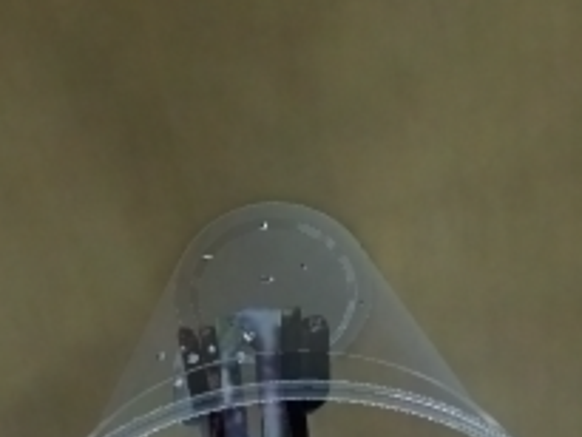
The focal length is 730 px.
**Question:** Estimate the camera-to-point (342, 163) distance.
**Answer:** 21.0 cm

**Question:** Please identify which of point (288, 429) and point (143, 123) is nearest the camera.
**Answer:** Point (288, 429)

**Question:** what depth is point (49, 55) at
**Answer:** 19.3 cm

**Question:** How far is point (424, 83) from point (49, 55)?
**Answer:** 10.2 cm

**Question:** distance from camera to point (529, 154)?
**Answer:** 21.2 cm

